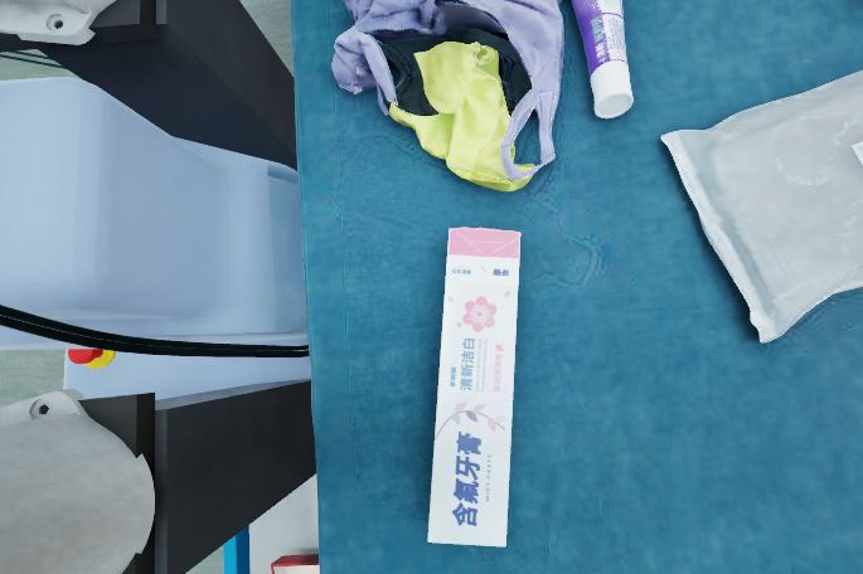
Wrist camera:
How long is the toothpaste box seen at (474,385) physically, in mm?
approximately 230 mm
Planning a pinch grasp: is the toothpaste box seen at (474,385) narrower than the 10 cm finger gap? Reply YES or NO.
YES
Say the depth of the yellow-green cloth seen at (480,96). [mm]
approximately 311 mm
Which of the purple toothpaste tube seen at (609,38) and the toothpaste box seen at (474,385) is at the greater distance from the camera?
the purple toothpaste tube
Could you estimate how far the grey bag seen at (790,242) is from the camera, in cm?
approximately 29.3 cm
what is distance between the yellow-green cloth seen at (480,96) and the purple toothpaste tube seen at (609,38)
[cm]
approximately 12.0 cm
